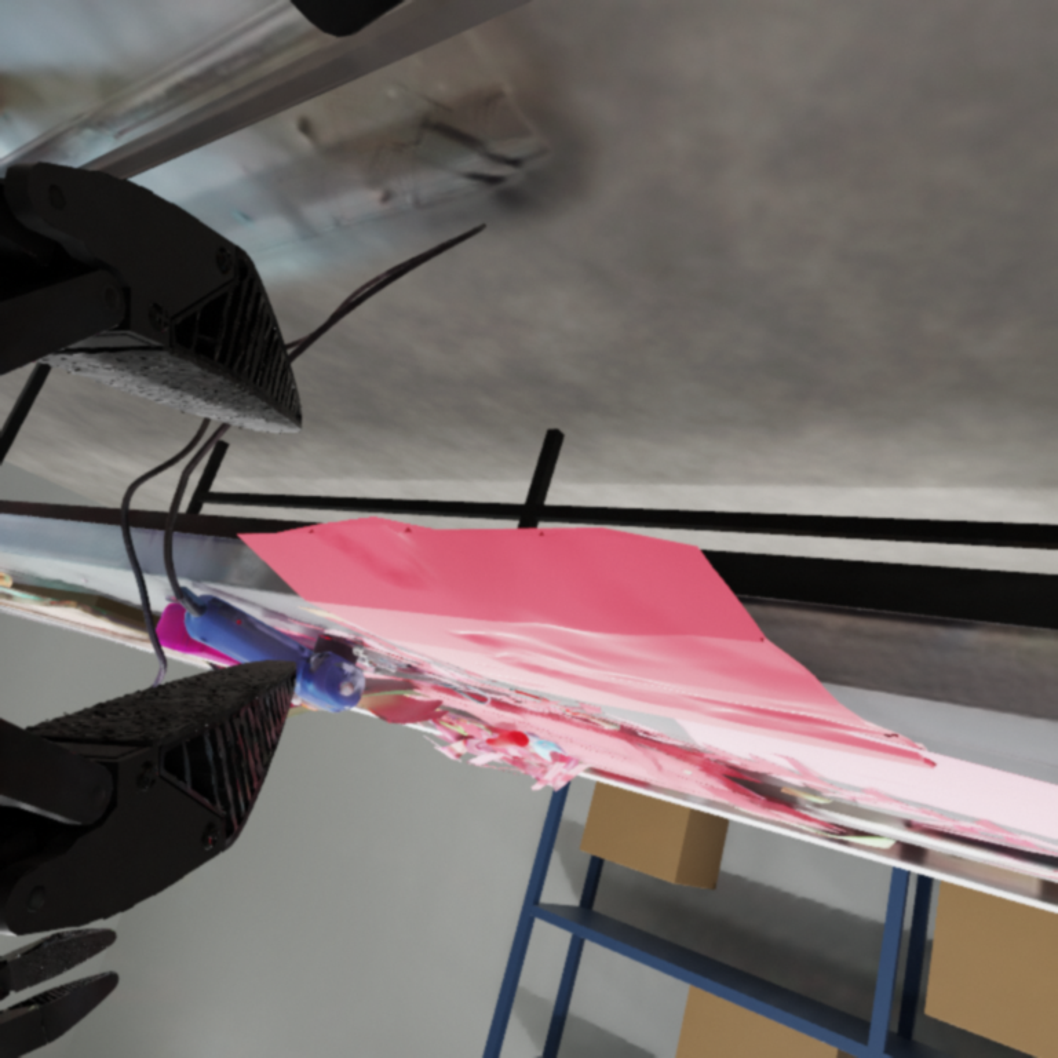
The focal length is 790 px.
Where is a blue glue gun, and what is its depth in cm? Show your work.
Pixel: (240, 633)
Edge pixels: (184, 616), (359, 700)
Size in pixels = √((359 - 184)² + (700 - 616)²) = 194 px
Physical size ≈ 10.8 cm
Distance = focal length × physical size / size in pixels = 790 × 10.8 / 194 = 44.0 cm
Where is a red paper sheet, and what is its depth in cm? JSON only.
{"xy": [608, 588], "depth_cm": 21.2}
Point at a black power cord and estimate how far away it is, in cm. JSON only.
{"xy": [459, 239], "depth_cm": 51.1}
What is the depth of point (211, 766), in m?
0.144
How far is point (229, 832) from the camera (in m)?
0.151
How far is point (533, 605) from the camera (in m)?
0.237
